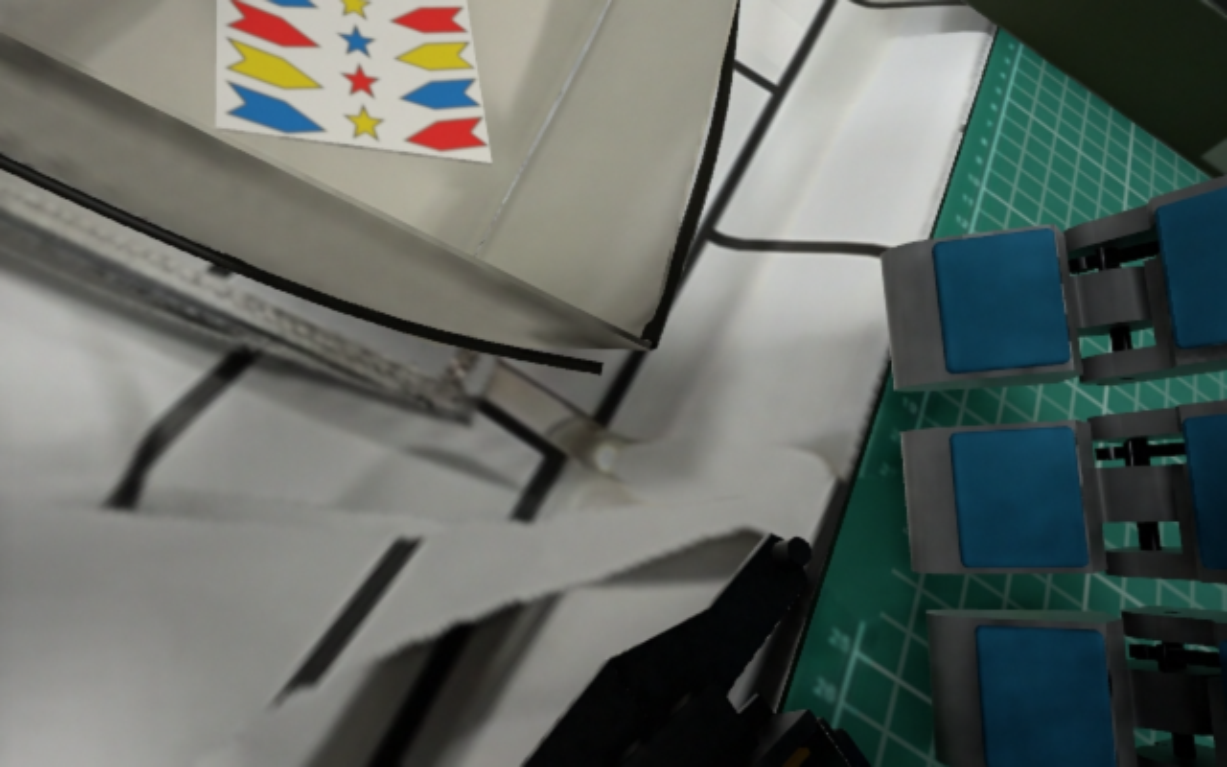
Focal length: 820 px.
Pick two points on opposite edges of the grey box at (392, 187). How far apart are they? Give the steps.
True span ≈ 11.7 cm
Endpoints: (44, 187), (708, 187)
Span in the image = 708 − 44 = 664 px
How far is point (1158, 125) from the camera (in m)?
0.288
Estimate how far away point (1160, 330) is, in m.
0.128
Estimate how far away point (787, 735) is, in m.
0.125
